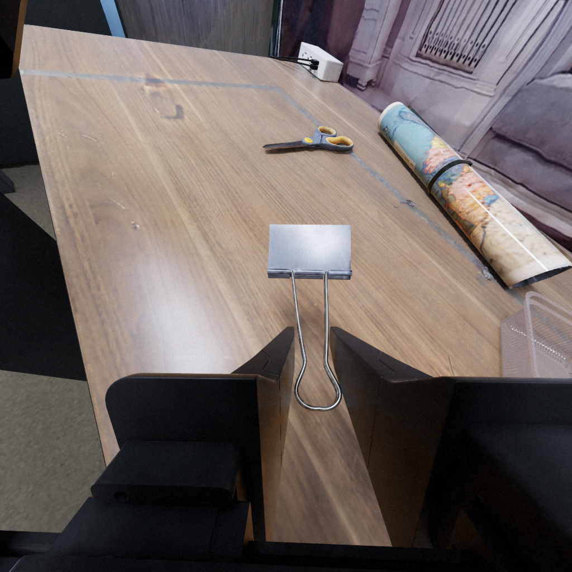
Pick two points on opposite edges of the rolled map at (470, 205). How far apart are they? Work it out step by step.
Real size ≈ 44.4 cm
Edge pixels: (378, 118), (546, 278)
Size in pixels = sqrt((546 - 378)^2 + (278 - 118)^2) = 232 px
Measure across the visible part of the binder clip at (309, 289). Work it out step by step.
Real size ≈ 9.9 cm
Edge pixels: (309, 224), (309, 410)
Size in pixels = 410 - 224 = 186 px
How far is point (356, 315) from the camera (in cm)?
21.3
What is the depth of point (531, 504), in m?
0.026
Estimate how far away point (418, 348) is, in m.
0.209
